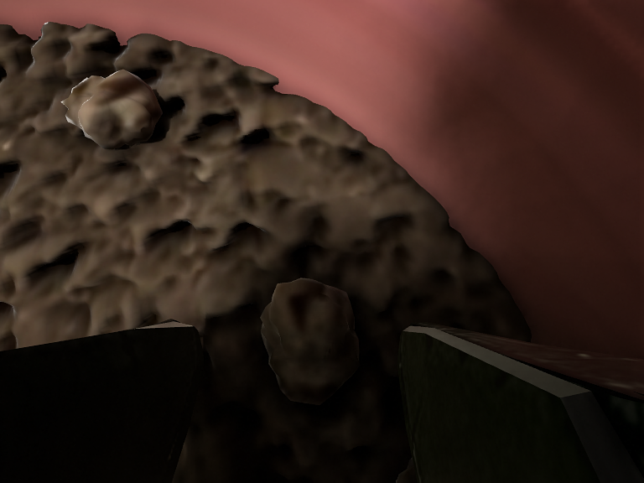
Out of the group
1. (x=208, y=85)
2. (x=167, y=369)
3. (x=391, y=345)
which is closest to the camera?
(x=167, y=369)

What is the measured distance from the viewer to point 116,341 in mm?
53

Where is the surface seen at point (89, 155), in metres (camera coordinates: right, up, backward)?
(-0.060, 0.022, -0.112)

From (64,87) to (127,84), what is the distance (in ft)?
0.096

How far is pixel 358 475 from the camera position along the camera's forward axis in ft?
0.282

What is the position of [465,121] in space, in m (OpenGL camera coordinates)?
(0.028, 0.023, -0.084)

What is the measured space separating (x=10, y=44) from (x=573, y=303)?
0.502 ft

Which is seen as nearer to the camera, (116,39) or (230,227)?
(230,227)

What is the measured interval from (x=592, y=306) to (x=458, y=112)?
4.3cm

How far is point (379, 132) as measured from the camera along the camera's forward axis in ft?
0.344

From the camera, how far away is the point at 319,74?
105 mm

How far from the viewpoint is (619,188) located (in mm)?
67

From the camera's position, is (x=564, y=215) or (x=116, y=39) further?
(x=116, y=39)

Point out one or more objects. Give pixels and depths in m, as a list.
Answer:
- soil clod [326,355]: 0.081 m

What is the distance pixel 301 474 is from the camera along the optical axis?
8.7 centimetres

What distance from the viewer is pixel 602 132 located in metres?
0.065

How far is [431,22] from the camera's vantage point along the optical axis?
7.9 centimetres

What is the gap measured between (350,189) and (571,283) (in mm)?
50
